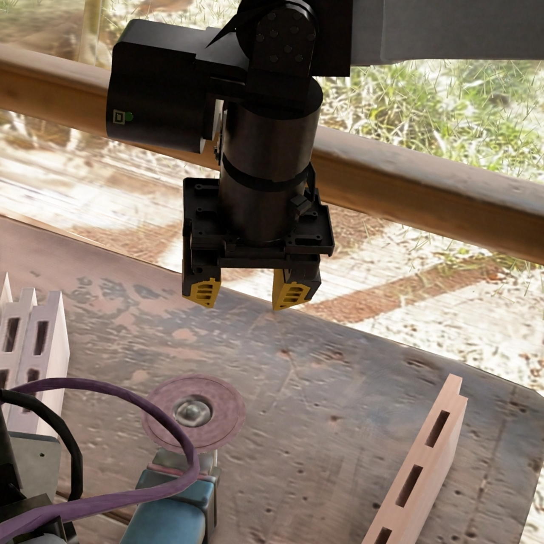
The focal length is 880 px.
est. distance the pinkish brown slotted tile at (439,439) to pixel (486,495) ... 10 cm
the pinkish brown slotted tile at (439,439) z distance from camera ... 69 cm
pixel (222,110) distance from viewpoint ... 66 cm
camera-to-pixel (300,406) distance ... 83 cm
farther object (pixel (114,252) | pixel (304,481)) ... pixel (114,252)
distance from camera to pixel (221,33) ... 48 cm
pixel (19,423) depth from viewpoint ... 69 cm
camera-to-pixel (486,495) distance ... 75 cm
